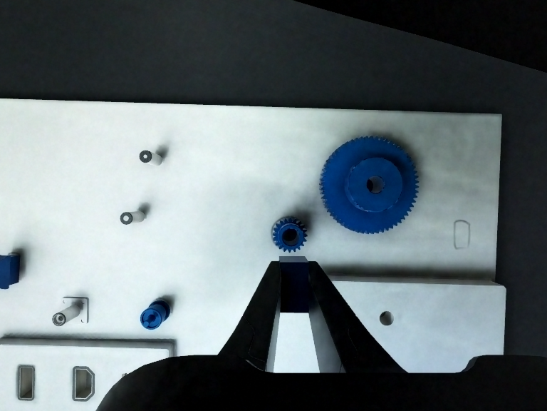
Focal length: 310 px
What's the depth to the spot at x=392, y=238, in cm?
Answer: 21.1 cm
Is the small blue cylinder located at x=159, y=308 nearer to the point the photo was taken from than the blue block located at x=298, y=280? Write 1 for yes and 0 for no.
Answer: 0
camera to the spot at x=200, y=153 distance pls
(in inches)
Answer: 8.3 in
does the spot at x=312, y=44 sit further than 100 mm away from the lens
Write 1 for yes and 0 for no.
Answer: 1
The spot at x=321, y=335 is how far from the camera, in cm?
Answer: 11.0 cm
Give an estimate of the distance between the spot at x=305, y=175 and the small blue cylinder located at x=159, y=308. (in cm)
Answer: 12.8 cm
